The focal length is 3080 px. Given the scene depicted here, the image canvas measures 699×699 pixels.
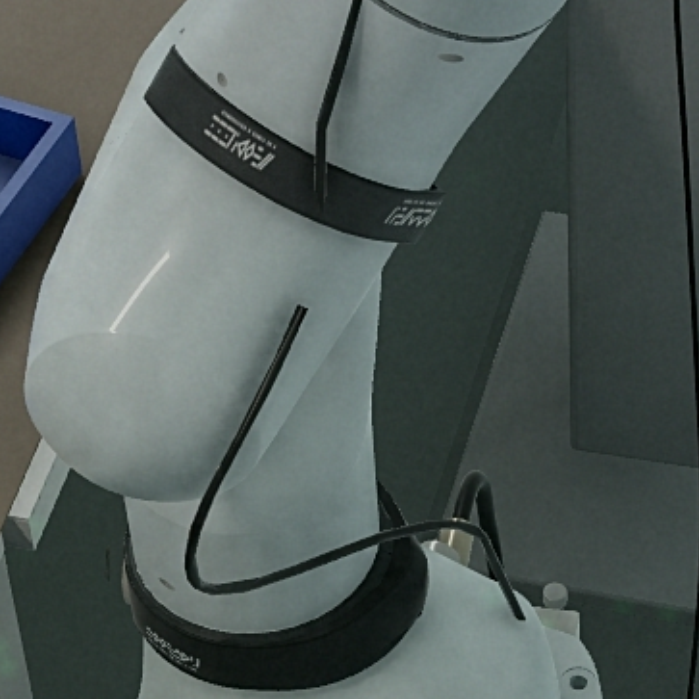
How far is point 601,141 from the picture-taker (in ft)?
7.18

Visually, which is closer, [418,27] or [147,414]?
[418,27]

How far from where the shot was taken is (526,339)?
2521 mm

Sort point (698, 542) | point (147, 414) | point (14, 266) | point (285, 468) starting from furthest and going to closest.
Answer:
1. point (698, 542)
2. point (14, 266)
3. point (285, 468)
4. point (147, 414)

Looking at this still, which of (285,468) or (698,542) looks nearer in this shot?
(285,468)

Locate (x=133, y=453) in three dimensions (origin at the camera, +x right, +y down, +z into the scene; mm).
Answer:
(-80, 39, 1142)

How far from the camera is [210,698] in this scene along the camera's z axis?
1367 millimetres

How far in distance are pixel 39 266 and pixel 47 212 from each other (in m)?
0.04

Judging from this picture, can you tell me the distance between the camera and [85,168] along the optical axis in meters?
1.62

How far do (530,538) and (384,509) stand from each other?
1.01 meters

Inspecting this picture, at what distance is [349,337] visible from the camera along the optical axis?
1.28m

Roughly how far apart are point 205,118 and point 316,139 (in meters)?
0.05

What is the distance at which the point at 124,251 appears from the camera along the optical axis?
1137mm

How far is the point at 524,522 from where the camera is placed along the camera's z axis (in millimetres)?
2388

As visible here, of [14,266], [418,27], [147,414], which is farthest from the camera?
[14,266]

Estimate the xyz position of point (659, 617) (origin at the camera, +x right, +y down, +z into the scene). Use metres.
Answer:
(0.235, 0.203, 2.336)

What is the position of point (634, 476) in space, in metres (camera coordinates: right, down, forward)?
(0.223, 0.100, 2.415)

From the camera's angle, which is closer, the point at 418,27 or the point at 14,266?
the point at 418,27

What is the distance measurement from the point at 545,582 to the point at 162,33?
1156 mm

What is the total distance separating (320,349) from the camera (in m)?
1.17

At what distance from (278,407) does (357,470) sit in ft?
0.50

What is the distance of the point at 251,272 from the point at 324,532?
0.21 meters

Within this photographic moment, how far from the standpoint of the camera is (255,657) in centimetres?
133.8
